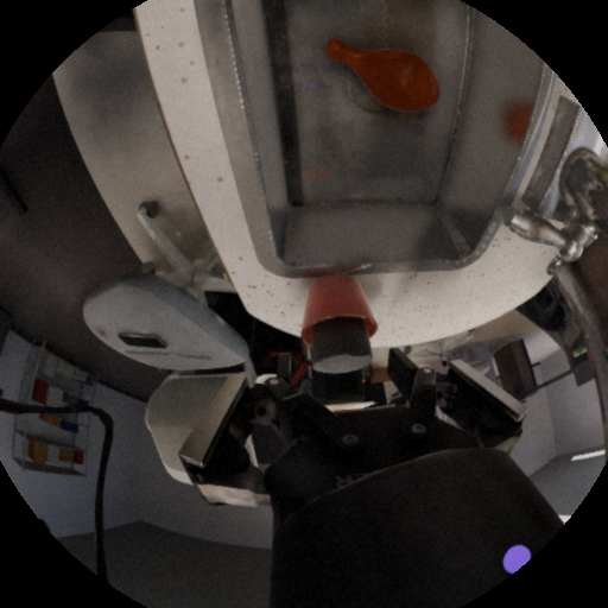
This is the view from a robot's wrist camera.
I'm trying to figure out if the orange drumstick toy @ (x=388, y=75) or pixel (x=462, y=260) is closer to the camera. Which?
That would be the orange drumstick toy @ (x=388, y=75).

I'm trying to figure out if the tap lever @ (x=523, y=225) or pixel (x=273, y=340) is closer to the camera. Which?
That would be the tap lever @ (x=523, y=225).

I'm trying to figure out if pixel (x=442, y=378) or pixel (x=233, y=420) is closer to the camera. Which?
That would be pixel (x=233, y=420).

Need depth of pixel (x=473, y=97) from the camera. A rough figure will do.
Close to 0.09 metres.

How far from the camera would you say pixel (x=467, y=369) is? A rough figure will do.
Roughly 0.10 metres from the viewpoint.

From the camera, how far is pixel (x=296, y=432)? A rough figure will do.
It's roughly 0.09 metres from the lens.

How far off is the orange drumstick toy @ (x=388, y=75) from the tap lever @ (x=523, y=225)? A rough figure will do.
Best guess: 0.12 metres.

